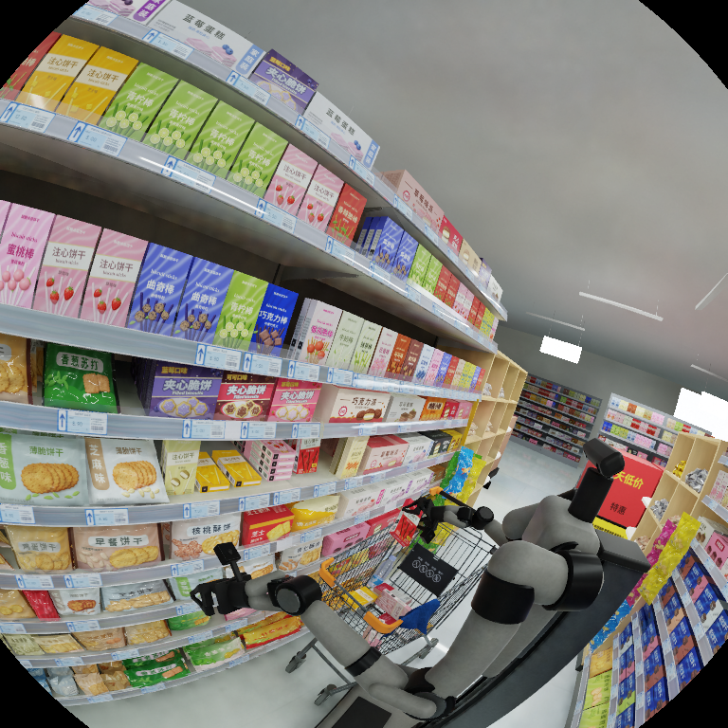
- Tell me how far it is between the yellow small snack box @ (232, 465) and the gray wire shopping cart @ (419, 558).
A: 42.2 cm B: 62.2 cm C: 91.9 cm
- C
- Which of the two, pixel (499, 361) or the gray wire shopping cart @ (419, 558), is further from the camera?
A: pixel (499, 361) B: the gray wire shopping cart @ (419, 558)
- A
- Let me check the distance from pixel (91, 360) to pixel (390, 245).
A: 42.5 cm B: 13.7 cm C: 74.9 cm D: 24.1 cm
- C
- How much more depth does pixel (433, 287) have than the yellow small snack box @ (232, 465)?
A: 25.1 cm B: 48.6 cm
- A
- Compute the depth of pixel (91, 360) in camera coordinates.
A: 40.4 cm B: 12.7 cm C: 22.6 cm D: 7.1 cm
- A
